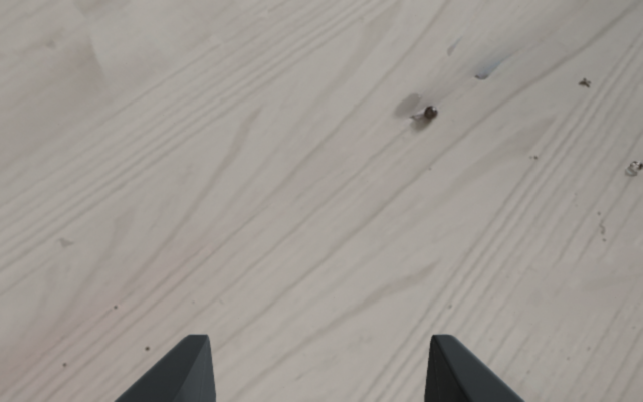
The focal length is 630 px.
- What depth would a depth sensor at the camera report for the spot at pixel (x=209, y=380)? Say it as you would aloud.
- eighty-six millimetres
- What depth would a depth sensor at the camera report for the spot at pixel (x=445, y=389)? Say it as you would aloud.
- seventy-six millimetres
- What depth would a depth sensor at the camera report for the spot at pixel (x=461, y=383)? Say it as you would aloud.
- sixty-nine millimetres
- What depth would a depth sensor at the camera report for the spot at pixel (x=188, y=392)? Say it as you would aloud.
- seventy-two millimetres
- What depth would a depth sensor at the camera report for the spot at pixel (x=473, y=400)? Say it as you would aloud.
- sixty-five millimetres
- What depth would a depth sensor at the camera report for the spot at pixel (x=142, y=395)? Say it as you would aloud.
- sixty-six millimetres
- Depth to the spot at pixel (x=456, y=351), please. Say it as you would aloud.
- seventy-eight millimetres
